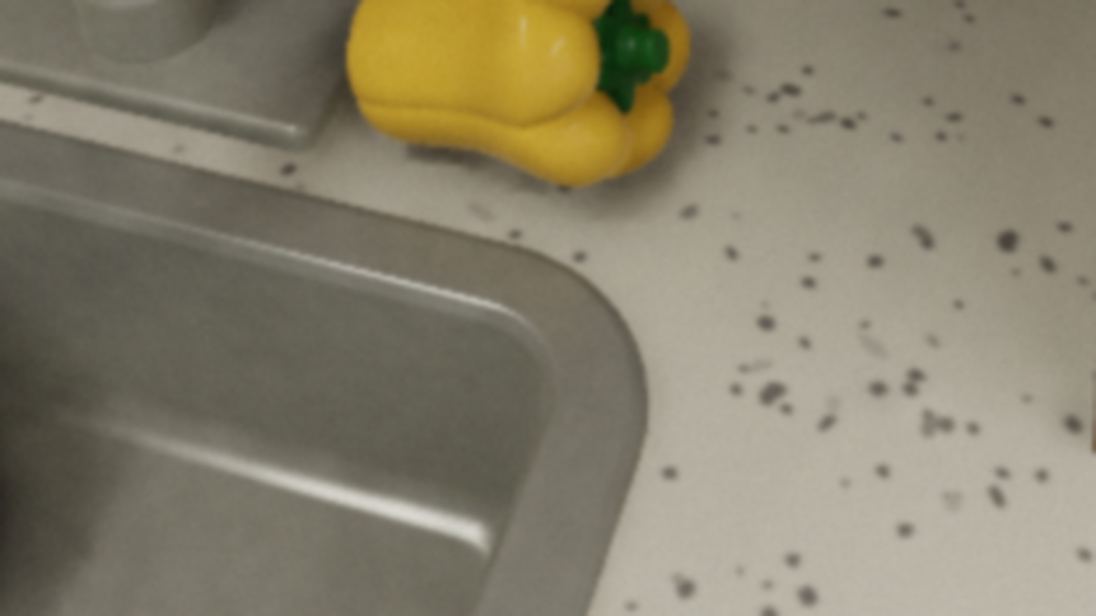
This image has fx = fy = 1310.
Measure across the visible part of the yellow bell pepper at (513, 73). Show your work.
Actual size ≈ 6.7 cm
Edges: (367, 122), (682, 17)
Size in the image = sqrt((682 - 367)^2 + (122 - 17)^2) = 332 px
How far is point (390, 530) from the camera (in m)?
0.29
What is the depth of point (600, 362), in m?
0.24
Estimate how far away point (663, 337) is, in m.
0.24
